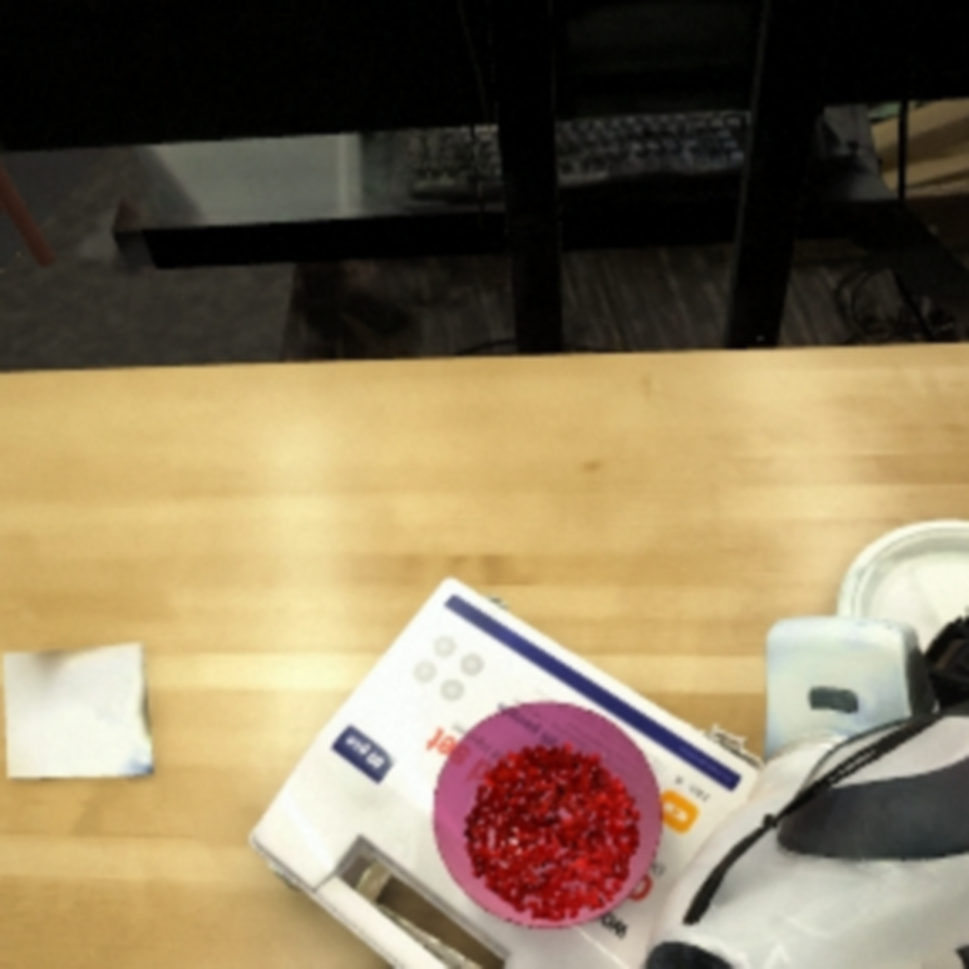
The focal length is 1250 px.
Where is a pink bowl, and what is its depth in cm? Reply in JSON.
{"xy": [630, 762], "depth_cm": 67.5}
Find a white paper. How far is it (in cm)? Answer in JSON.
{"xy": [109, 718], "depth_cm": 85.3}
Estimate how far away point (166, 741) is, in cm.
83.9
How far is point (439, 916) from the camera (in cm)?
74.9
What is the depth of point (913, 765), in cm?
44.4
